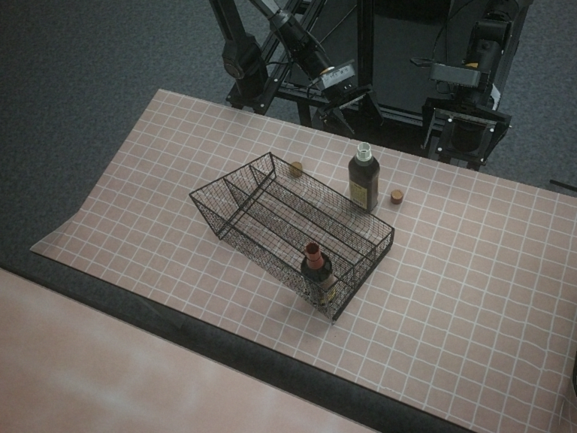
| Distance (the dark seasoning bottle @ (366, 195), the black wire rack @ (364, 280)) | 7 inches |
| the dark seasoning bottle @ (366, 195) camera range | 44 inches |
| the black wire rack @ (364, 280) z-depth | 43 inches |
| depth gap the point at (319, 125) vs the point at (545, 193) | 31 inches |
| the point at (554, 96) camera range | 86 inches |
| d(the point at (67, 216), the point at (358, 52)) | 63 inches |
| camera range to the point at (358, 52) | 46 inches |
